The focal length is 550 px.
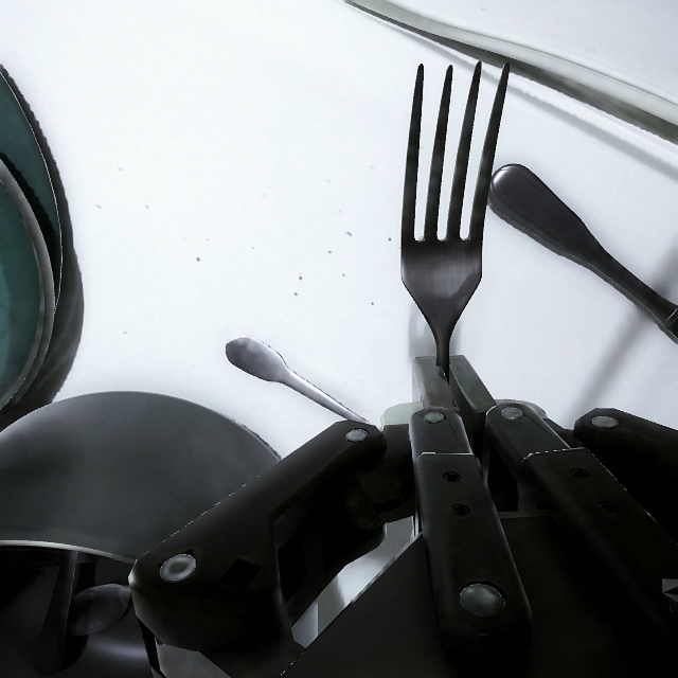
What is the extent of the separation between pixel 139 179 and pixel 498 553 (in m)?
0.222

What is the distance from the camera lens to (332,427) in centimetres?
12.2

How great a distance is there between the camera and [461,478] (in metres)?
0.094

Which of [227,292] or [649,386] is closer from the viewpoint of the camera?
[227,292]

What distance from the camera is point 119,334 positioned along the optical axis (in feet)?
0.877

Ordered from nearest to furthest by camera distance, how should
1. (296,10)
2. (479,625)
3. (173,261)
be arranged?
1. (479,625)
2. (296,10)
3. (173,261)

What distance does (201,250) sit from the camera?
25.5 centimetres

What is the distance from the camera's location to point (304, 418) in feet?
0.942

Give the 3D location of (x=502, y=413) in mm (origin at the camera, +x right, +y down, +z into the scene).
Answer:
(37, 17, 125)

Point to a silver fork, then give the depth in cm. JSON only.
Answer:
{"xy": [429, 280], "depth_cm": 15.5}

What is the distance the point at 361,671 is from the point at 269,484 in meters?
0.039

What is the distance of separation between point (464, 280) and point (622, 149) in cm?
15.8

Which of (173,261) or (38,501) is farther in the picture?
(173,261)

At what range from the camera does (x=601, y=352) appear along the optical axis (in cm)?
28.0

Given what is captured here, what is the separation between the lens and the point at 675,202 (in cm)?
26.0

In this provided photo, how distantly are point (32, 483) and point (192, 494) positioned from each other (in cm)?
5.3

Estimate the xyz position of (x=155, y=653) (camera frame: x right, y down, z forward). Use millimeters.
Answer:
(-30, 51, 91)

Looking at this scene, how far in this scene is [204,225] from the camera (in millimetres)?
251
